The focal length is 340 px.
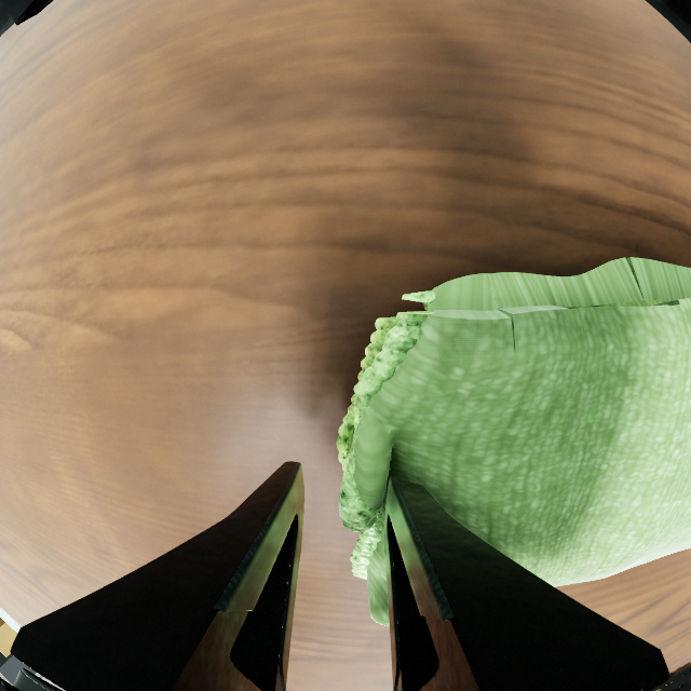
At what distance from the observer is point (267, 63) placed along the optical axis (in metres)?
0.099

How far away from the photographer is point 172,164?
0.359ft

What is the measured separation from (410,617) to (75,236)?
0.620 ft

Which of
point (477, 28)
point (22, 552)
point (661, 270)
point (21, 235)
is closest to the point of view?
point (661, 270)

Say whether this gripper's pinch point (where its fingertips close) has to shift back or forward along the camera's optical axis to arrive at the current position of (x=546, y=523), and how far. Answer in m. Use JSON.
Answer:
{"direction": "back", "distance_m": 0.029}

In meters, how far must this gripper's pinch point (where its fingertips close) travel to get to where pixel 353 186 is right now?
0.089

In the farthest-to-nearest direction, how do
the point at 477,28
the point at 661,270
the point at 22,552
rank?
the point at 22,552, the point at 477,28, the point at 661,270

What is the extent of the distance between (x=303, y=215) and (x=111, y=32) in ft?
0.587

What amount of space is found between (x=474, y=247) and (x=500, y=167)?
0.030 meters

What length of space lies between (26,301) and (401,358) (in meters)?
0.196

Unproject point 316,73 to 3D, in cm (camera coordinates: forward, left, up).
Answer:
(9.8, 1.0, 9.9)

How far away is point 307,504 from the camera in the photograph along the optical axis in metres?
0.120

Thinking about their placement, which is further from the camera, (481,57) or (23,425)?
(23,425)

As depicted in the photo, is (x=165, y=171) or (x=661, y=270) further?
(x=165, y=171)

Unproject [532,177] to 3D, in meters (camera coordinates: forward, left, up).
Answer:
(0.094, -0.063, 0.056)

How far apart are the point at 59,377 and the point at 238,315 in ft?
0.365

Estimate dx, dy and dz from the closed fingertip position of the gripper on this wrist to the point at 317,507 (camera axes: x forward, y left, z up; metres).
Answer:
(0.028, 0.010, -0.024)

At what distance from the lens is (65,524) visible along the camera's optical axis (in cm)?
15.0

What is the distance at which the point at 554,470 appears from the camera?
6.0 cm

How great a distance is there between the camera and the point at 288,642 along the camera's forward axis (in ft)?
0.201

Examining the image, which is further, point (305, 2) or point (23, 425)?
point (23, 425)

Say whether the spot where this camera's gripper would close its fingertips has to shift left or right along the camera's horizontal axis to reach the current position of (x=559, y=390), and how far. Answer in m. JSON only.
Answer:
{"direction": "right", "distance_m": 0.041}

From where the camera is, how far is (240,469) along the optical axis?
0.122m

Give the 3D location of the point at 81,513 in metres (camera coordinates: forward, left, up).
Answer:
(0.144, 0.155, -0.099)

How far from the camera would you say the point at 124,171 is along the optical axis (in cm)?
11.2

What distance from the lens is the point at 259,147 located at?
105mm
